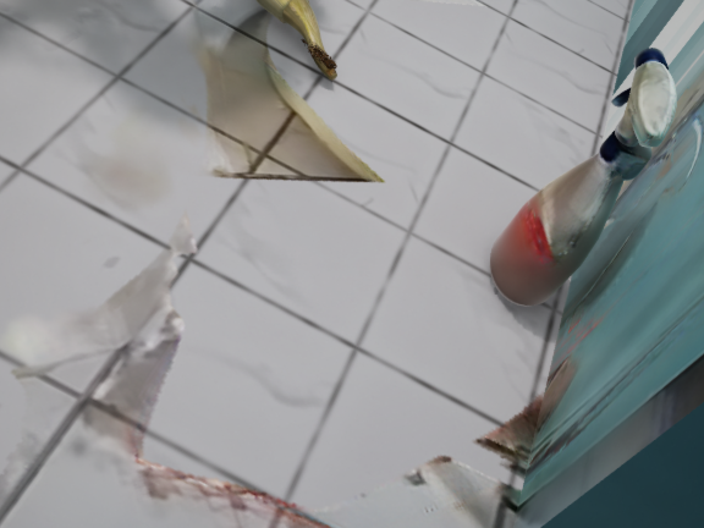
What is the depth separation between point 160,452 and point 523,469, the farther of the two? About 0.093 m.
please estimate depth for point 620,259 About 0.707 m.
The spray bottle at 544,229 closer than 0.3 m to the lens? No.
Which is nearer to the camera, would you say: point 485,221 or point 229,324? Point 229,324.
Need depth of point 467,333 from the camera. About 0.731 m.
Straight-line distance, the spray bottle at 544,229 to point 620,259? About 0.067 m.
